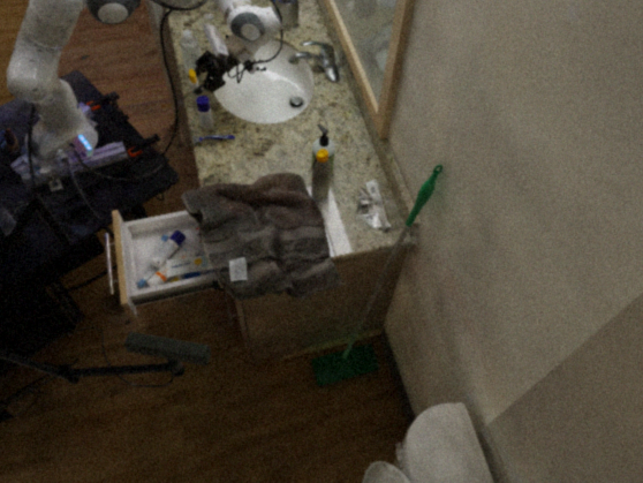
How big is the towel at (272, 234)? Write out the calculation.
Physical size ≈ 33.6 cm
Endpoints: (206, 257), (322, 218)
Size in the image = √((322 − 206)² + (257 − 218)²) = 122 px
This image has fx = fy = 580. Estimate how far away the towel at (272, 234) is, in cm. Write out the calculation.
Distance = focal length × physical size / size in the image = 580 × 33.6 / 122 = 159.7 cm
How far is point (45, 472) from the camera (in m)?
2.005
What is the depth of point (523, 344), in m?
1.185
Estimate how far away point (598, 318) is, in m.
0.921
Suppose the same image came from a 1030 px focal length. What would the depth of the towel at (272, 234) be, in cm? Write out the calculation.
Distance = focal length × physical size / size in the image = 1030 × 33.6 / 122 = 283.7 cm
